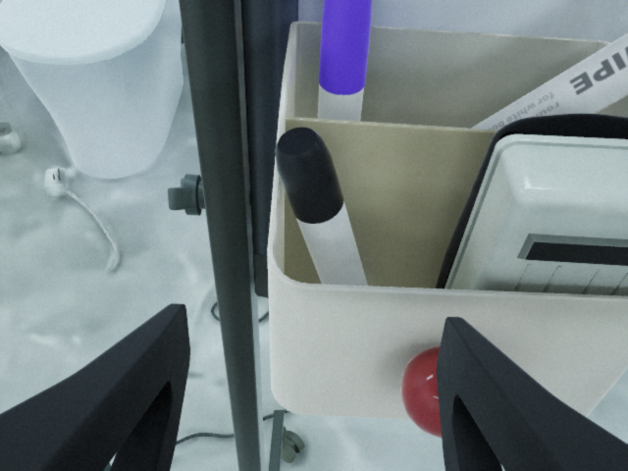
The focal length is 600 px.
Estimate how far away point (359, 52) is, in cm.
20.3
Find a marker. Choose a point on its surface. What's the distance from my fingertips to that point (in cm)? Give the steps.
Where the fingertips would meet: at (314, 334), depth ≈ 11.7 cm
Marker: at (329, 249), depth ≈ 19.9 cm
Forward = object depth - fingertip depth = 19.9 - 11.7 = 8.2 cm
Right of the fingertips ≈ 0.5 cm
Down from the fingertips ≈ -1.5 cm
Straight-line distance = √(forward² + right² + down²) = √(8.2² + 0.5² + (-1.5)²) = 8.4 cm
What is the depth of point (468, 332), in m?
0.104
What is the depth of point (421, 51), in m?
0.226
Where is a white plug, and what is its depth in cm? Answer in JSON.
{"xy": [52, 181], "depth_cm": 153.7}
